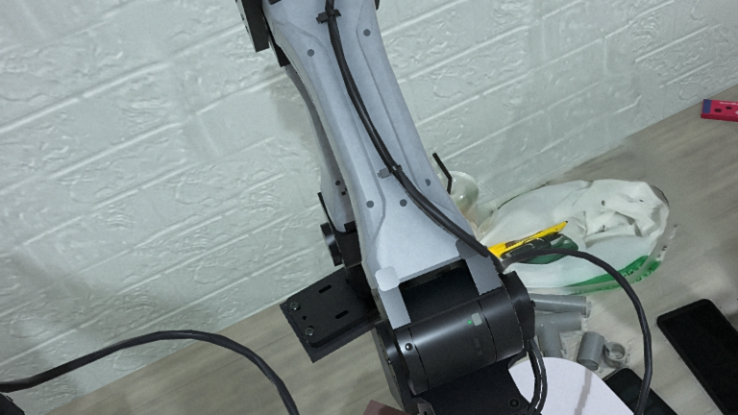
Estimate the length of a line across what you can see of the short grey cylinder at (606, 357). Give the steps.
True span ~ 6.0 cm
Edge pixels: (579, 344), (622, 365)
Span in pixels = sqrt((622 - 579)**2 + (365 - 344)**2) = 48 px
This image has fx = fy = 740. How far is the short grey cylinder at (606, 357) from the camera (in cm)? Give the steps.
Depth = focal length * true span / span in pixels = 740 * 6.0 / 48 = 92.5 cm
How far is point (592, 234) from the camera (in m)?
1.069
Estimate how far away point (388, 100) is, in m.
0.414
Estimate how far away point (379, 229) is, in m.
0.404
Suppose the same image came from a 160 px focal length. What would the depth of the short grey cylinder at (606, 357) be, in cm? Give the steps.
Depth = focal length * true span / span in pixels = 160 * 6.0 / 48 = 20.0 cm
